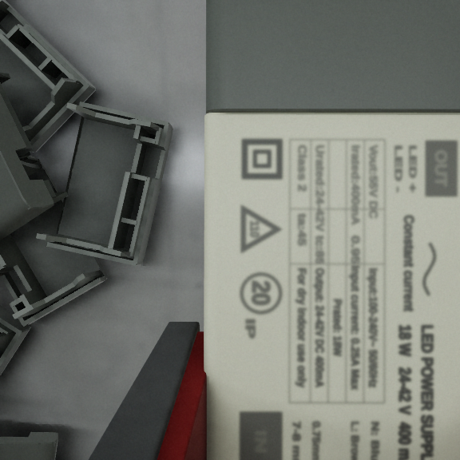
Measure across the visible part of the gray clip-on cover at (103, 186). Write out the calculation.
Physical span ~ 4.0 cm
Edges: (88, 255), (121, 111)
Span in pixels = sqrt((121 - 88)**2 + (255 - 111)**2) = 148 px
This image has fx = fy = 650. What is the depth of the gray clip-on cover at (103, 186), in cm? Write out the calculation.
Depth = focal length * physical span / span in pixels = 650 * 4.0 / 148 = 17.6 cm
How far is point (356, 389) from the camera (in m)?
0.088
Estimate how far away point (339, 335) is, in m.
0.088
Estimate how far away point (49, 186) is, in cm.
16.6
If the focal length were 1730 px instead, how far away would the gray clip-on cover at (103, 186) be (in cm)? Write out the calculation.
Depth = focal length * physical span / span in pixels = 1730 * 4.0 / 148 = 46.8 cm
